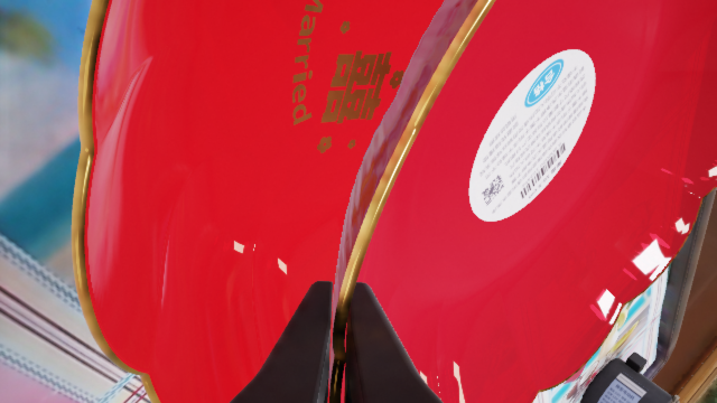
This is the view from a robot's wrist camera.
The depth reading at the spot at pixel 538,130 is 16.1 cm.
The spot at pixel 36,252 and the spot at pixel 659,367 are 70.7 cm apart.
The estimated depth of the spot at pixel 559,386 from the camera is 52.6 cm.
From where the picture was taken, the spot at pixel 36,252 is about 15.3 cm away.
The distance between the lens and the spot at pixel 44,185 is 14.6 cm.
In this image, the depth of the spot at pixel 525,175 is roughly 16.9 cm.
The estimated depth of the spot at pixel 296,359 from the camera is 8.6 cm.
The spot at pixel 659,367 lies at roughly 72.3 cm from the camera.
